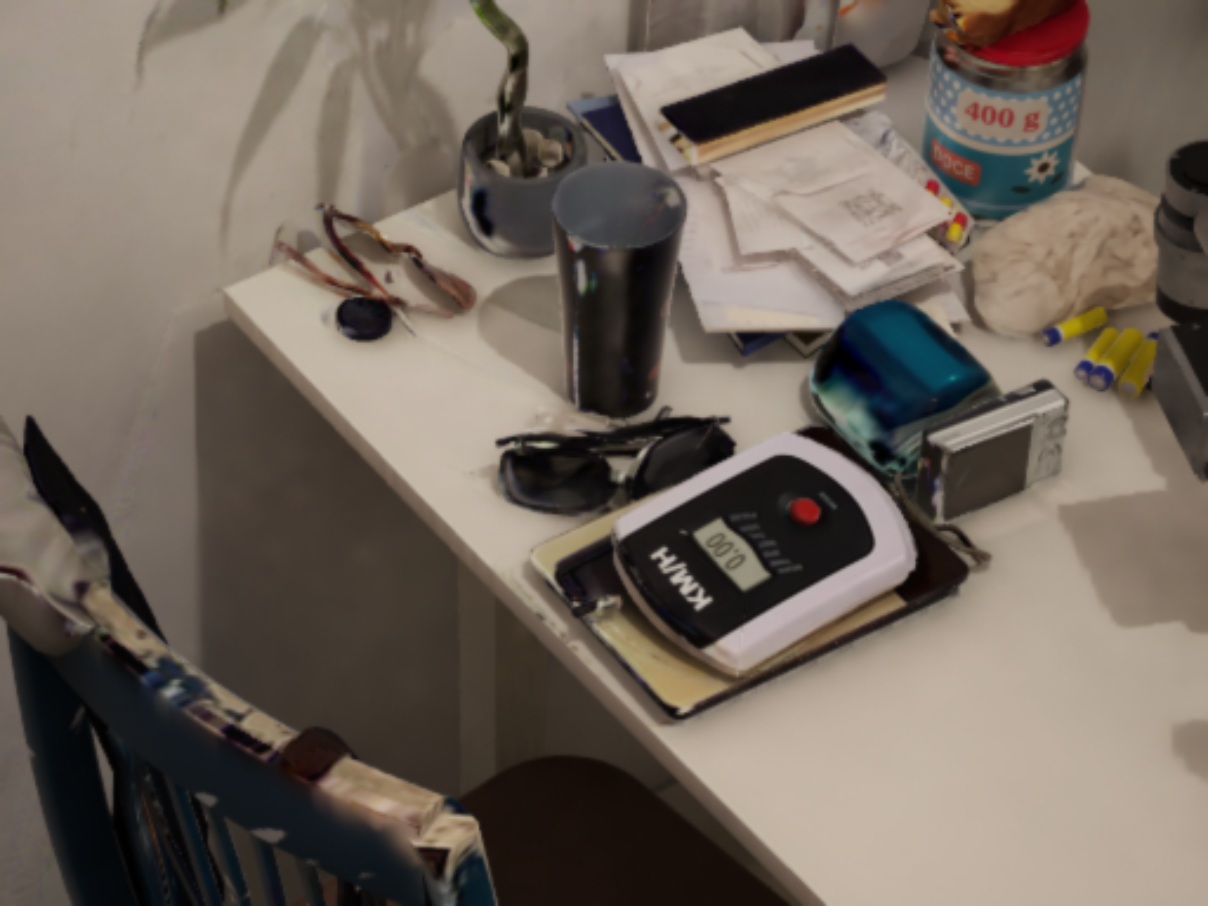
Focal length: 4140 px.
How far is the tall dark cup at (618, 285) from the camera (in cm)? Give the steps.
Physical size ≈ 15.3 cm
Endpoints: (618, 160), (618, 419)
Apparent size = 419 − 160 = 259 px
Distance from the camera = focal length × physical size ÷ apparent size = 4140 × 15.3 ÷ 259 = 244.6 cm
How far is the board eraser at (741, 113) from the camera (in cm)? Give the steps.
Physical size ≈ 14.2 cm
Endpoints: (668, 139), (877, 67)
Apparent size = √((877 − 668)² + (139 − 67)²) = 221 px
Distance from the camera = focal length × physical size ÷ apparent size = 4140 × 14.2 ÷ 221 = 266.0 cm
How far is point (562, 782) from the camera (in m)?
2.639
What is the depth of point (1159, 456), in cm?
239.4
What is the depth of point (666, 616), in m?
2.222
